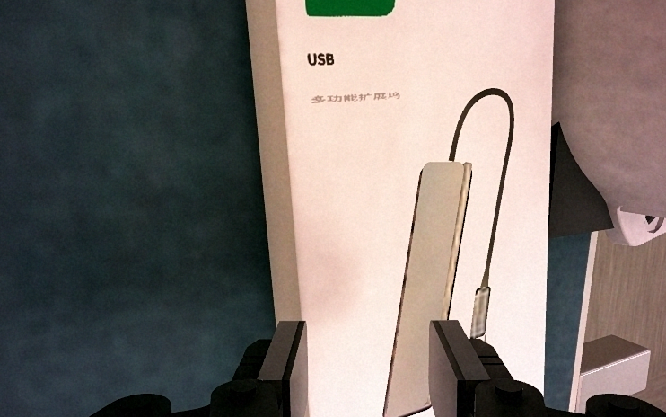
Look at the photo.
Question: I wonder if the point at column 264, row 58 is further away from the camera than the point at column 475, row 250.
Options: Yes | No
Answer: No

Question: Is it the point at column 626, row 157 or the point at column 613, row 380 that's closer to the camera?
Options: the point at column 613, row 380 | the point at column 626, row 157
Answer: the point at column 626, row 157

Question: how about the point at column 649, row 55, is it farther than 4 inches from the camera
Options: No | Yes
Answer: Yes

